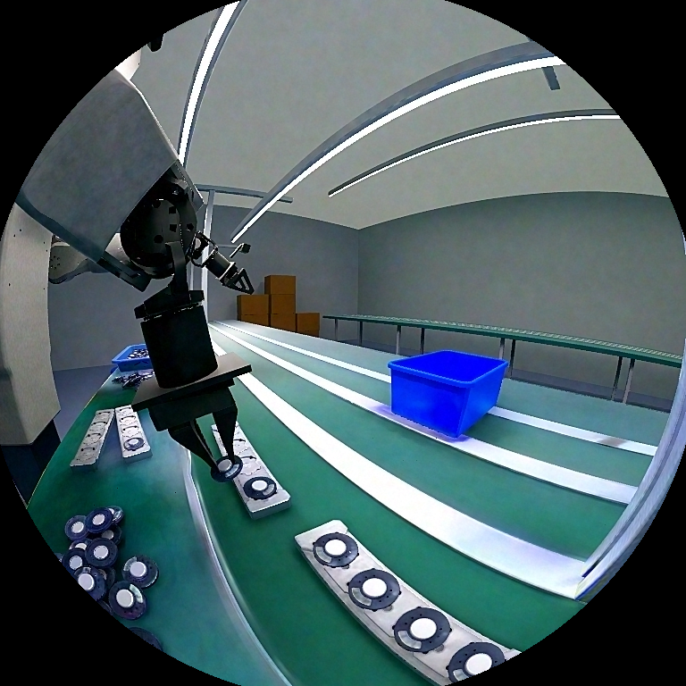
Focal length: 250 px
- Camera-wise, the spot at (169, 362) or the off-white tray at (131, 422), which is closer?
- The spot at (169, 362).
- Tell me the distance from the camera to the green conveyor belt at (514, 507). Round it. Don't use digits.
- Eighteen centimetres.
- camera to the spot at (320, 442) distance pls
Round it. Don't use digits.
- Thirty-five centimetres.
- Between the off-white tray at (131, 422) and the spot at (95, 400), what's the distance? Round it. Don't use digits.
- Twenty-three centimetres.
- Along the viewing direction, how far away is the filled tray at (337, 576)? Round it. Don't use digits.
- Thirteen centimetres.
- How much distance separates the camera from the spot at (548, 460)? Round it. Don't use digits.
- Twenty-four centimetres.
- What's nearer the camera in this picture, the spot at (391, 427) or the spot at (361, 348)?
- The spot at (391, 427).
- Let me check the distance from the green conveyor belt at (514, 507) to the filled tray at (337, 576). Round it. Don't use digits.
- Twenty centimetres.
